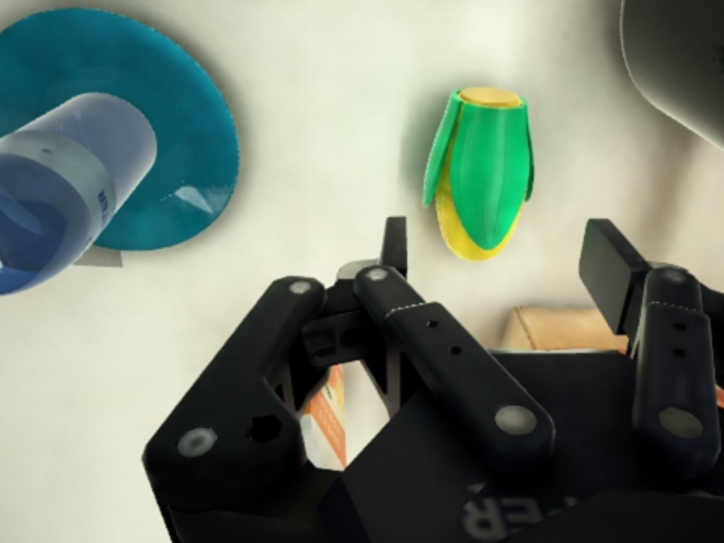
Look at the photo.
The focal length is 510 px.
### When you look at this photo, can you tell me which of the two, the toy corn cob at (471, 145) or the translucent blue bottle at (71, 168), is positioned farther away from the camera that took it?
The toy corn cob

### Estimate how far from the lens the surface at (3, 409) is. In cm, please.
29.2 cm

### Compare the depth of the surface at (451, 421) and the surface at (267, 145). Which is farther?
The surface at (267, 145)

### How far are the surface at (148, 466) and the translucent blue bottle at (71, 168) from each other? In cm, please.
11.0 cm

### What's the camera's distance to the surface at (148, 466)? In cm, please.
7.9 cm

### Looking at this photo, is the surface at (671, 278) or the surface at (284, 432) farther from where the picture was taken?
The surface at (671, 278)

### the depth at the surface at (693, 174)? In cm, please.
24.6 cm

